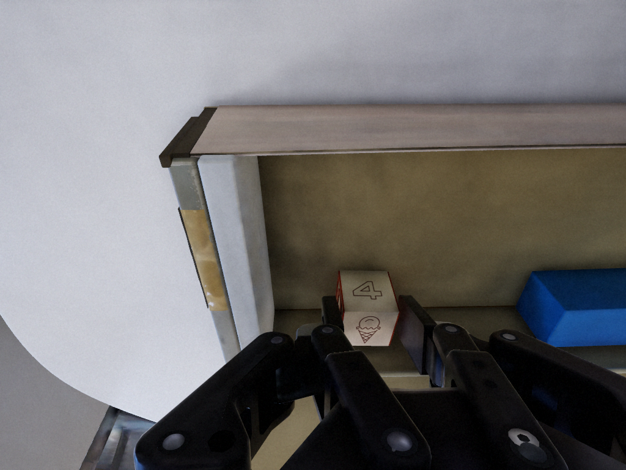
farthest of the point at column 591, row 253 and the point at column 430, row 118	the point at column 591, row 253
nearest pick (the point at column 170, row 298, the point at column 510, row 78)	the point at column 510, row 78
the point at column 481, row 303 depth value	0.196 m
the point at column 82, row 235 depth estimate	0.163 m
range to the point at column 365, row 73	0.120 m
spatial distance the point at column 510, row 78 to the point at column 82, row 235	0.203 m
